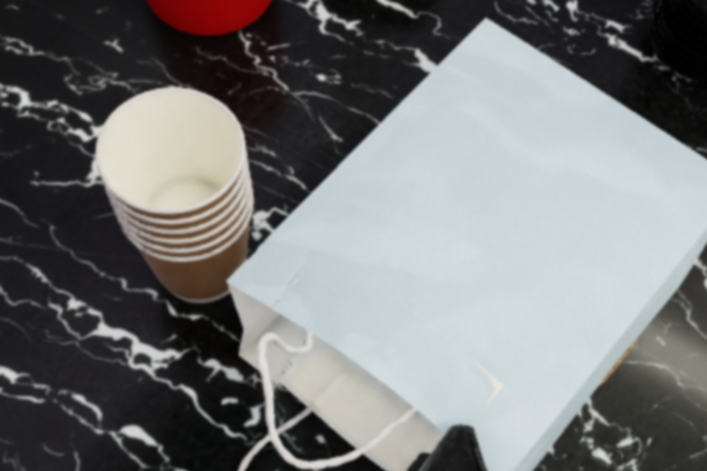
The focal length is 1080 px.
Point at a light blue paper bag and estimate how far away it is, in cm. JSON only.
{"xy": [504, 161], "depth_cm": 68.5}
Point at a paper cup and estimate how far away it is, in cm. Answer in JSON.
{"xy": [178, 146], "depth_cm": 70.3}
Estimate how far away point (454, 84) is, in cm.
71.6
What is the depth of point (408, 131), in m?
0.70
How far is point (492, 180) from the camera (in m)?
0.68
